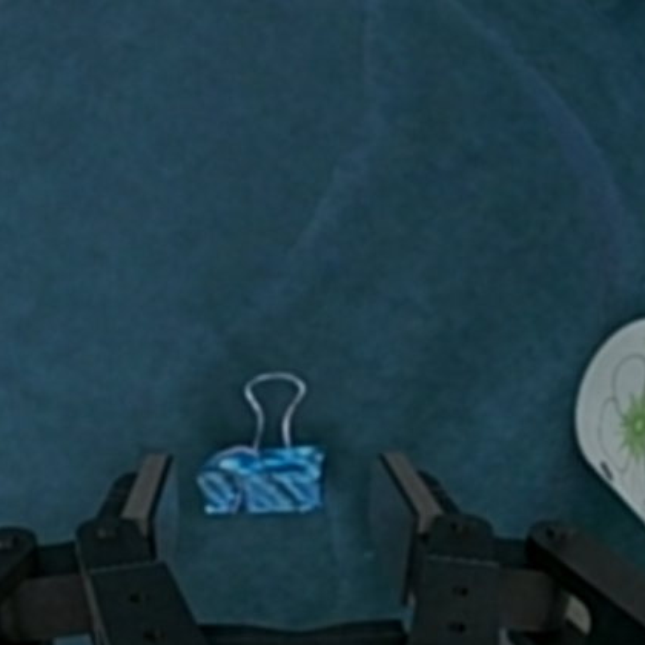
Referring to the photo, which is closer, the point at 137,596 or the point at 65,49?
the point at 137,596

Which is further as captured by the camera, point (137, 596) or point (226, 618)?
point (226, 618)

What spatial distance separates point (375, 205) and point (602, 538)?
13.6 centimetres

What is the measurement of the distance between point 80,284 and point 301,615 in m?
0.119

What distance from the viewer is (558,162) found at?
16.7cm

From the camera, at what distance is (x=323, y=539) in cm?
17.6

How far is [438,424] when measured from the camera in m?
0.175

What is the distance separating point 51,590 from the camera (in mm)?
95

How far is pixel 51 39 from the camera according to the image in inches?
5.56

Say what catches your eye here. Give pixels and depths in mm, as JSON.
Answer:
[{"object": "blue binder clip", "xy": [220, 489], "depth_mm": 160}]

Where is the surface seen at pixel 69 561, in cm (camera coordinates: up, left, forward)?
(-4.3, 4.5, 10.1)

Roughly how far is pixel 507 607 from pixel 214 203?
115 mm

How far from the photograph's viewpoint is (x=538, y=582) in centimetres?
10.6

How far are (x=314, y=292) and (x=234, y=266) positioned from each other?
22 millimetres

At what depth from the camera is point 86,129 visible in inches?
5.79

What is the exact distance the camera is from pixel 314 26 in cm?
15.1

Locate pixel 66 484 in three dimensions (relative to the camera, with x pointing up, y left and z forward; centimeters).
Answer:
(-4.6, 7.2, 16.2)
